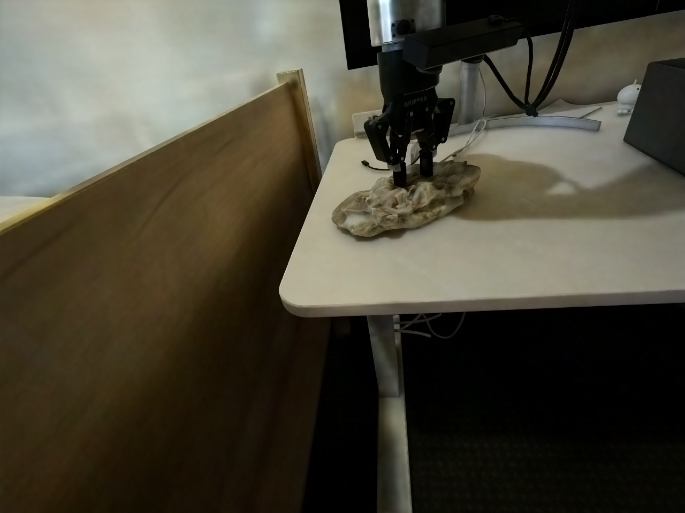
d_depth(the surface at <469, 102>, the cream clothes located at <416, 207>) (m):
0.35
the surface at <565, 35> observed depth (m):
0.27
the surface at <432, 85> z-depth (m):
0.38
direct distance the cream clothes located at <416, 207>–the surface at <44, 1> (m):
1.16
